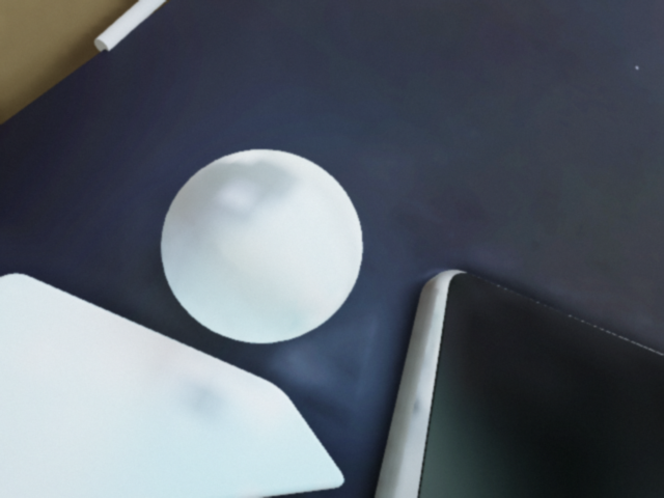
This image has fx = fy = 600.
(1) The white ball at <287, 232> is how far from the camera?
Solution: 156 mm
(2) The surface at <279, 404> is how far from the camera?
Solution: 172 mm
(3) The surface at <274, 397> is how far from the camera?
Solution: 172 mm
